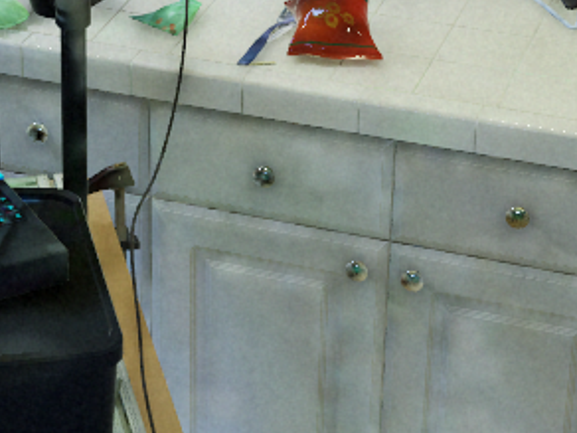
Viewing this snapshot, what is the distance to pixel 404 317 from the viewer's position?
290.2cm

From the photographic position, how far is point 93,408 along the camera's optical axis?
2.139 metres

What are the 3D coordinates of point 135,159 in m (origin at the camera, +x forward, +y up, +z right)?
(2.914, 0.078, -0.208)

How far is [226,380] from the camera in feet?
9.999

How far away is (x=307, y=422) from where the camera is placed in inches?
119.62

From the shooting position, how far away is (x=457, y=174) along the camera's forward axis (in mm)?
2771

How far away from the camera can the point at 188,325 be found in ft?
9.912

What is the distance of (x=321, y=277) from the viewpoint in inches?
114.87

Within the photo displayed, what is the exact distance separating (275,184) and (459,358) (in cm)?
34.2

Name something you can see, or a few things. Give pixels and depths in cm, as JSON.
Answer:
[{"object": "red snack bag", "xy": [336, 38], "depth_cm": 281.9}]

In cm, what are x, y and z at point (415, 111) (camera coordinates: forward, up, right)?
(273.2, 13.3, 16.1)

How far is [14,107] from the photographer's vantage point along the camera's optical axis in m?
2.935

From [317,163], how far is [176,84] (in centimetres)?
21.2
